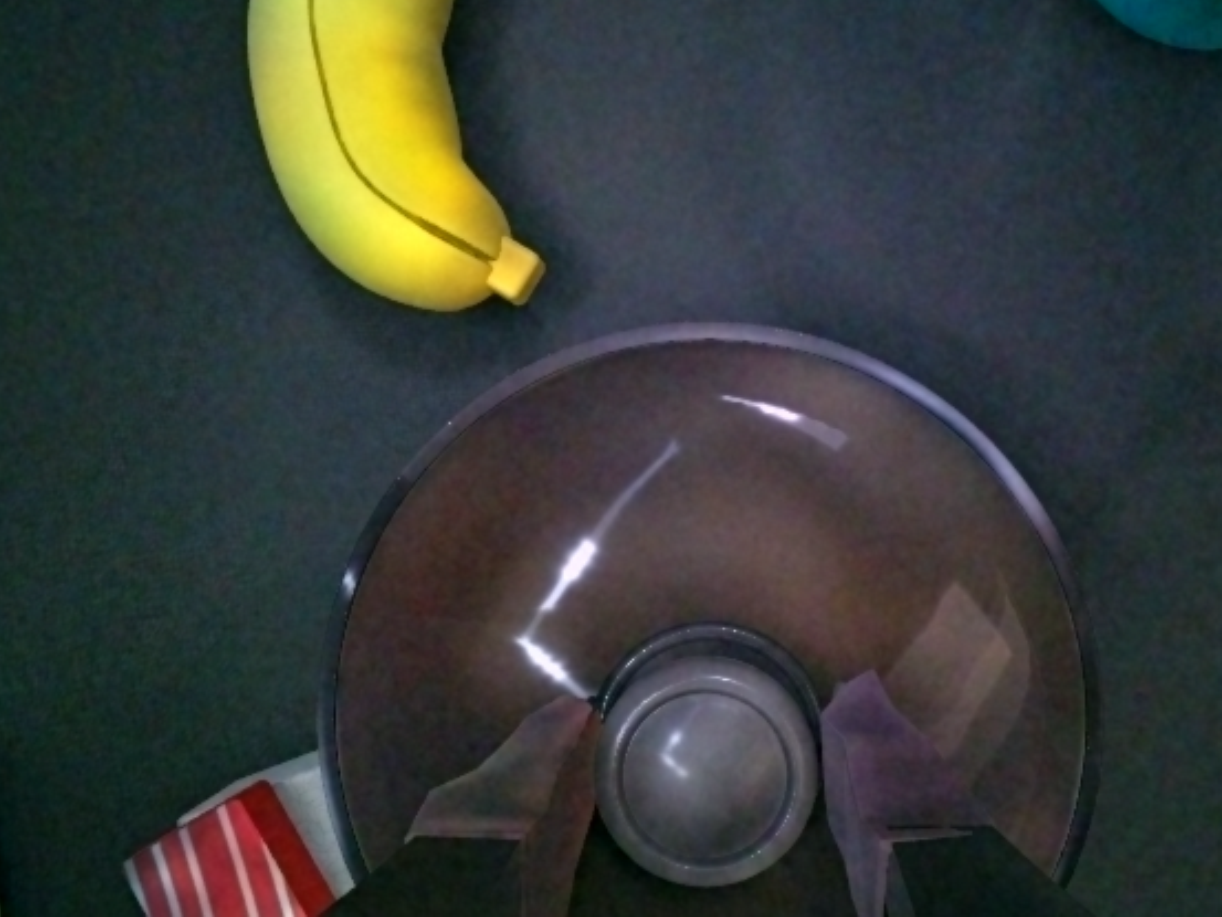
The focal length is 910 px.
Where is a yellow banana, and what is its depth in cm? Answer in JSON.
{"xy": [405, 164], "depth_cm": 16.5}
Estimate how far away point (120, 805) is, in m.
0.20
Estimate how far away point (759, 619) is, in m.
0.13
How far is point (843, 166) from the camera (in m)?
0.20
